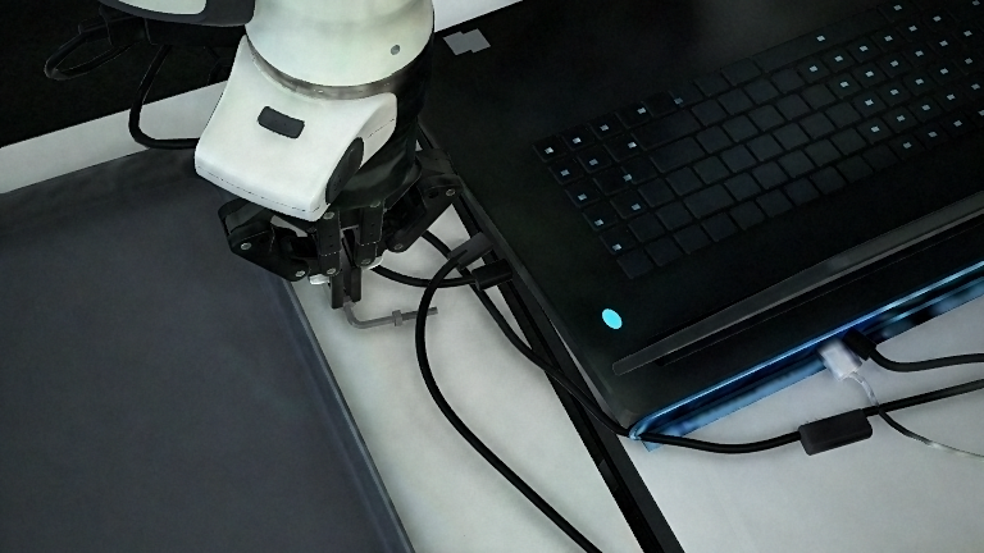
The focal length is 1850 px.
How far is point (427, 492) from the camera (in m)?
0.986
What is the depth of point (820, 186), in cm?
106.3
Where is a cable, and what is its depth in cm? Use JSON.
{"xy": [595, 407], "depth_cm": 99.6}
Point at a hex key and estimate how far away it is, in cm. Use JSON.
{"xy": [347, 307], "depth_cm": 103.9}
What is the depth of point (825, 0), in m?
1.155
